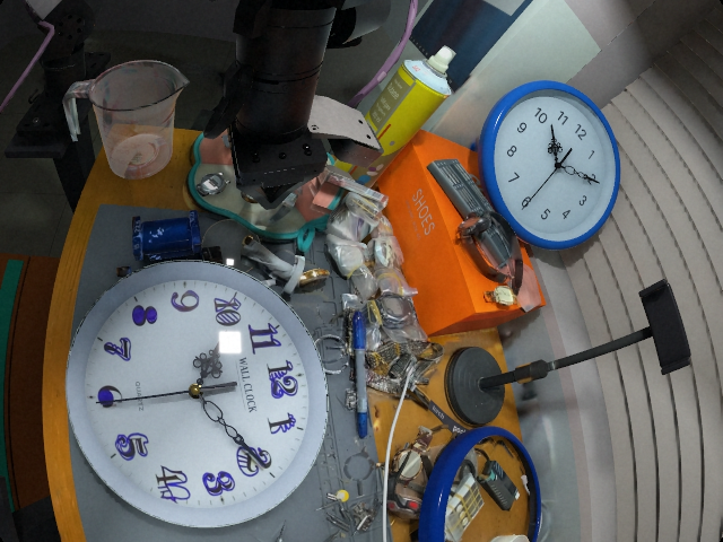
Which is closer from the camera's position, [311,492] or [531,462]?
[311,492]

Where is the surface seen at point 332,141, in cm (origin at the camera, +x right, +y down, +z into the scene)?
(-2.5, -11.1, 25.0)

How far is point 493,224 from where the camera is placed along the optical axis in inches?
14.01

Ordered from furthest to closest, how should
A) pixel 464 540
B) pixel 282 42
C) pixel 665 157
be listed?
pixel 665 157 → pixel 464 540 → pixel 282 42

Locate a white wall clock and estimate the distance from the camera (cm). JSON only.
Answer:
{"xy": [182, 420], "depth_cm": 18.9}

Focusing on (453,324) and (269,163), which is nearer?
(269,163)

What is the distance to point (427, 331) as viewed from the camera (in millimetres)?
376

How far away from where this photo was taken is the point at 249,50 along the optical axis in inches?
5.32

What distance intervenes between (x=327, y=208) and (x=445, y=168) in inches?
6.35

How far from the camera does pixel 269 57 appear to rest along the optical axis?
138mm

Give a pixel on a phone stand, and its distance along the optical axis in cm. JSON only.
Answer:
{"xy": [473, 395], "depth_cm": 37.2}

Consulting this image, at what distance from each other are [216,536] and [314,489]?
10.8 cm

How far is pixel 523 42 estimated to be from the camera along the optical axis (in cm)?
29.9

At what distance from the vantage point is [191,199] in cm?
30.5

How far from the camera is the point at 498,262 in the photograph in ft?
1.115

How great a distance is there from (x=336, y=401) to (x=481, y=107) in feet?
1.502

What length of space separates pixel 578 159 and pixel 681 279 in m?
0.252

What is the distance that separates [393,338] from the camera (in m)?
0.346

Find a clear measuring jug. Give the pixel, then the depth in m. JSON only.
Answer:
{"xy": [136, 105], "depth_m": 0.275}

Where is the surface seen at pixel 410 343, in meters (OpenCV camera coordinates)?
(0.058, 0.087, 0.357)
